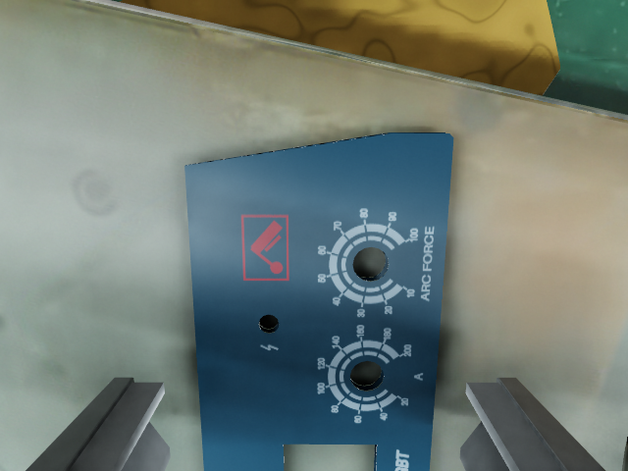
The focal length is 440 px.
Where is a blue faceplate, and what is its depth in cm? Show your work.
Location: (254, 250)
Endpoints: (318, 145), (318, 444)
Size in pixels = 444 - 145 = 299 px
Physical size ~ 7.9 cm
Depth = focal length * physical size / size in pixels = 440 * 7.9 / 299 = 11.6 cm
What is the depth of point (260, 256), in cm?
10.6
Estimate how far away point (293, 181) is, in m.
0.102
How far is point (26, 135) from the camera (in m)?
0.105
